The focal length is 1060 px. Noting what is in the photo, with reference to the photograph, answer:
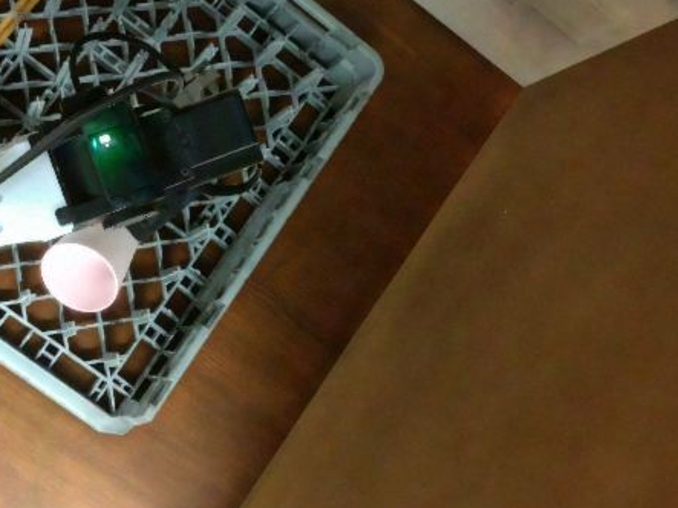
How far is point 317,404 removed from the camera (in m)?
1.173

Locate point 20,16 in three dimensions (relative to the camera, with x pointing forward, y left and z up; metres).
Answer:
(1.093, 0.335, 0.251)

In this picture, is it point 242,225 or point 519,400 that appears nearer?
point 519,400

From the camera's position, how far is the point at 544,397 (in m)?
0.811

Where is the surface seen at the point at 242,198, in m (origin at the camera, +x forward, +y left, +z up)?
(1.192, 0.109, 0.063)

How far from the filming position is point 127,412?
3.498 feet

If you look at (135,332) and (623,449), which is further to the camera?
(135,332)

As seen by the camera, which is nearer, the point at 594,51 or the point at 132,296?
the point at 132,296

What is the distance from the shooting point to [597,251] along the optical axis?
89.2 centimetres

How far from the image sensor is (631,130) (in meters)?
0.994

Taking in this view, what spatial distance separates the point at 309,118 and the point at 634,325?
1.827ft

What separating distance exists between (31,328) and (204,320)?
17.9cm

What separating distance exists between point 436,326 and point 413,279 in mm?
146

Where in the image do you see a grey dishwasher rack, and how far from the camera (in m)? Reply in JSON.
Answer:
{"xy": [282, 23], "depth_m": 1.214}

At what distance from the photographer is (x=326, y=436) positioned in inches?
43.11

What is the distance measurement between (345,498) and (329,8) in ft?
1.922

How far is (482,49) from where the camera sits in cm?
131.6

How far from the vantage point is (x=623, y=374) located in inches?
29.42
